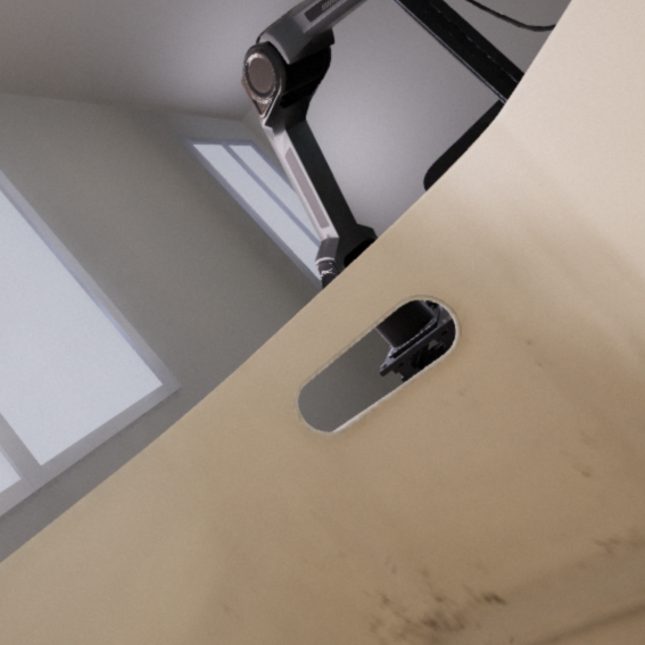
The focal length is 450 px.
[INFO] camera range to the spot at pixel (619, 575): 17.9 cm.
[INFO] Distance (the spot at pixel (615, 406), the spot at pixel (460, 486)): 6.1 cm.
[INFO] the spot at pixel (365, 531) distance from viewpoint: 20.5 cm.
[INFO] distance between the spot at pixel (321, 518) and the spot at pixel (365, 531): 2.0 cm.
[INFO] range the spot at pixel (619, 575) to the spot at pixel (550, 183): 13.7 cm.
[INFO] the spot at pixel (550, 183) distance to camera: 13.2 cm.
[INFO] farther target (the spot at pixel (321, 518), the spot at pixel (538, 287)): The spot at pixel (321, 518).
